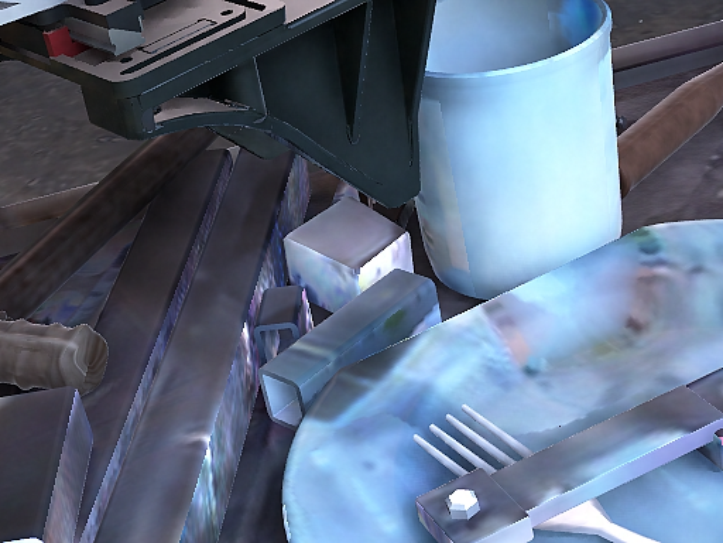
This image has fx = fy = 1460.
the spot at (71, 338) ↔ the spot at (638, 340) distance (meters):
0.168
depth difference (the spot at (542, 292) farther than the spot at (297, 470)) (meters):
0.060
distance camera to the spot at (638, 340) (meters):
0.439
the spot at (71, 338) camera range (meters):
0.416
